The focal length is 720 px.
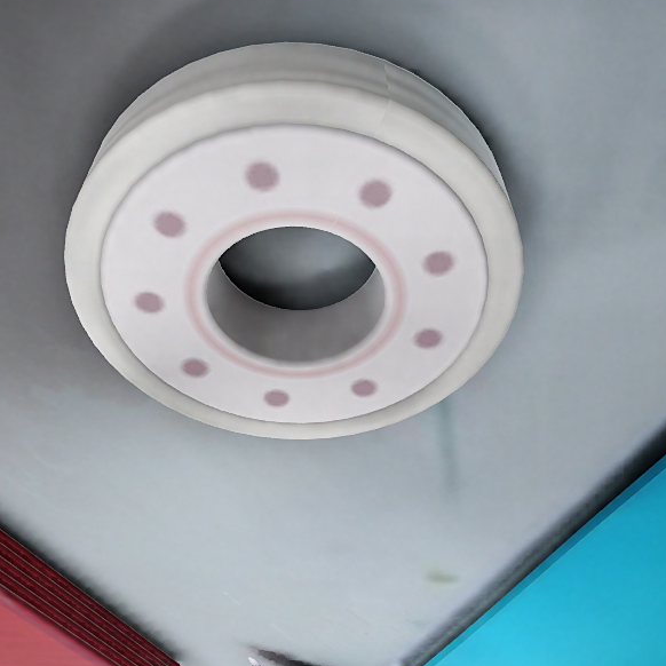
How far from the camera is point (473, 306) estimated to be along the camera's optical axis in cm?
8.5

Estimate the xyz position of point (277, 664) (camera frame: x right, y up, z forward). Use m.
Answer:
(-0.014, -0.085, 0.185)

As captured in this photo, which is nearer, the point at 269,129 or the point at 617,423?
the point at 269,129

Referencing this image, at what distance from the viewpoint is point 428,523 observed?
0.140 meters

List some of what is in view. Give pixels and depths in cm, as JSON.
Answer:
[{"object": "white tape roll", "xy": [197, 135], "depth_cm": 7.0}, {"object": "red strips", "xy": [64, 620], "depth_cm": 14.7}]

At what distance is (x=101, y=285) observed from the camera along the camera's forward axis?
83 millimetres

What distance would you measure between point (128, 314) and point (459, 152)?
4.2cm

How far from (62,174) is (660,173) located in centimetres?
7.2

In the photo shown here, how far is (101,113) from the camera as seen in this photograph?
8.1cm

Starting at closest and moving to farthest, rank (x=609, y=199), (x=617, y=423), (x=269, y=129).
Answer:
(x=269, y=129)
(x=609, y=199)
(x=617, y=423)

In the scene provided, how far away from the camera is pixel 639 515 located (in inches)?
5.04

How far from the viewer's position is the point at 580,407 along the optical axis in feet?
0.383

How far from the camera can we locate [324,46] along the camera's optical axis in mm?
74

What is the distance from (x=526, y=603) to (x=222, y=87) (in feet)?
0.415

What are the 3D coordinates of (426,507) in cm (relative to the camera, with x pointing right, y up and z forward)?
(1.8, -3.3, 13.6)

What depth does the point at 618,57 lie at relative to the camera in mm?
77

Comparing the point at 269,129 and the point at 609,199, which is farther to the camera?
the point at 609,199

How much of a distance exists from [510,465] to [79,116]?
0.089m
